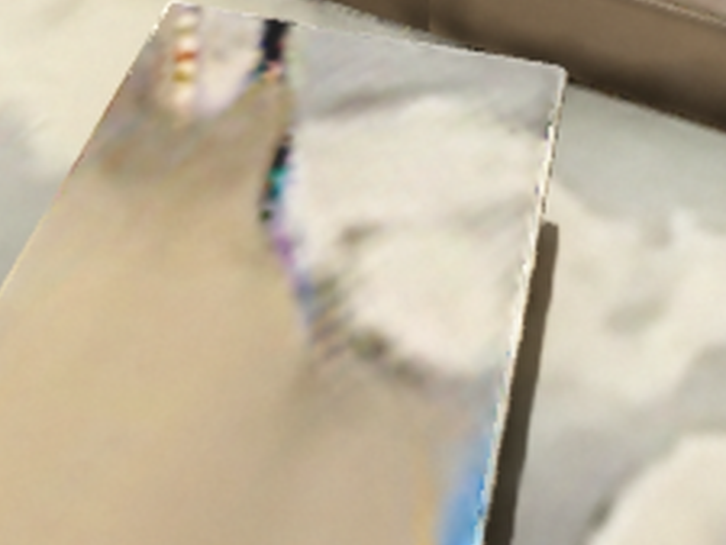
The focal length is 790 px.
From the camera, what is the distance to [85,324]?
0.082m

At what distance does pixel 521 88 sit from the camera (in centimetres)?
9.0

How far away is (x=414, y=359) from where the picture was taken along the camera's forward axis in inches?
3.03

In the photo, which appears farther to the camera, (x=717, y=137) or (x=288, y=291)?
(x=717, y=137)

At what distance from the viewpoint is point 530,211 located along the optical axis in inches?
3.24

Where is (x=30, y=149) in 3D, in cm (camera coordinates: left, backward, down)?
(5.4, -14.0, -2.1)

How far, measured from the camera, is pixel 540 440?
0.111 m

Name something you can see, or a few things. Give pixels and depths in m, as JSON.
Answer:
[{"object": "short wooden block", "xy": [166, 524], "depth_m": 0.073}]

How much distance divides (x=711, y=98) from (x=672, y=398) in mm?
50

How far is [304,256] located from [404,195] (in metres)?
0.012

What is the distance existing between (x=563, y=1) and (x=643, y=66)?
0.058 feet

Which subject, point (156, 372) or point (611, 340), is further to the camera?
point (611, 340)

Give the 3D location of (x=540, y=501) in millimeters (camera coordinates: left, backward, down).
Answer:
(-24, -108, 30)

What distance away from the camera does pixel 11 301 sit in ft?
0.276

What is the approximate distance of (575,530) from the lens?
0.106 meters

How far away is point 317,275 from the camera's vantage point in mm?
82

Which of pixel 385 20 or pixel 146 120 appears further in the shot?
pixel 385 20

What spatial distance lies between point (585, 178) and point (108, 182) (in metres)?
0.074
